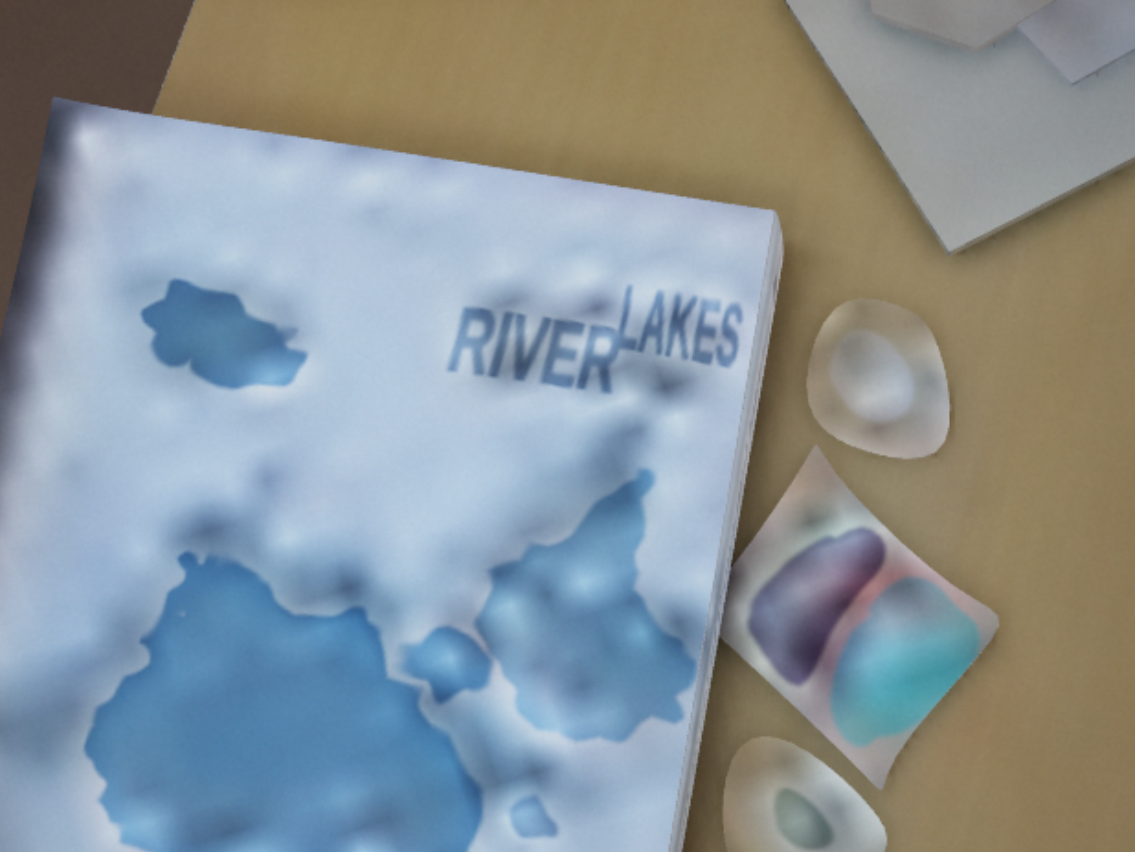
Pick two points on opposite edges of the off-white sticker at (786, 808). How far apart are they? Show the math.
Physical size: about 3.9 cm
Edge pixels: (723, 808), (870, 808)
Size in the image = 870 - 723 = 147 px
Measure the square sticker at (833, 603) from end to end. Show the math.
Physical size: about 6.9 cm
Edge pixels: (758, 532), (938, 702)
Size in the image = sqrt((938 - 758)^2 + (702 - 532)^2) = 248 px
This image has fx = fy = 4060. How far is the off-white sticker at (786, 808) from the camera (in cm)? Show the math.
Distance = focal length * physical size / size in the image = 4060 * 3.9 / 147 = 107.7 cm
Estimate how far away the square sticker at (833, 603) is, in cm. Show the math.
Distance = focal length * physical size / size in the image = 4060 * 6.9 / 248 = 113.0 cm
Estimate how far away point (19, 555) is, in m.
1.102
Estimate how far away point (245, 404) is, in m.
1.117
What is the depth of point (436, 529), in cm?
110.0
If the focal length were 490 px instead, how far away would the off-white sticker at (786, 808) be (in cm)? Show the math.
Distance = focal length * physical size / size in the image = 490 * 3.9 / 147 = 13.0 cm
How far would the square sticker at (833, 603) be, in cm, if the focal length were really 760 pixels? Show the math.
Distance = focal length * physical size / size in the image = 760 * 6.9 / 248 = 21.1 cm
